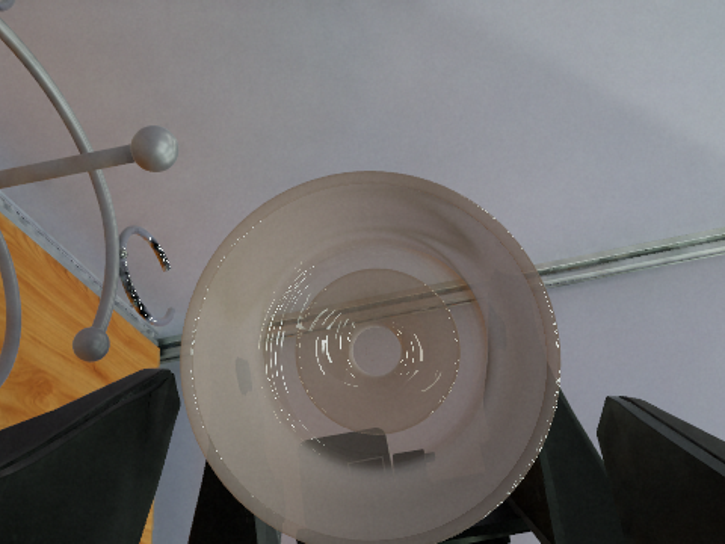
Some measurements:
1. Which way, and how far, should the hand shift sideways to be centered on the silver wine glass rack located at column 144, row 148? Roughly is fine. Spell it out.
left seven centimetres
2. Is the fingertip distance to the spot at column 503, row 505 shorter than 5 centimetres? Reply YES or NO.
NO
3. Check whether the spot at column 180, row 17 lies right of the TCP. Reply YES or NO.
NO
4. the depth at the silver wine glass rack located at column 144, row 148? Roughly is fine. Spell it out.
nineteen centimetres
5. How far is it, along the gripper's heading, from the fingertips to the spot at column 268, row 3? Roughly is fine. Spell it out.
forty-one centimetres
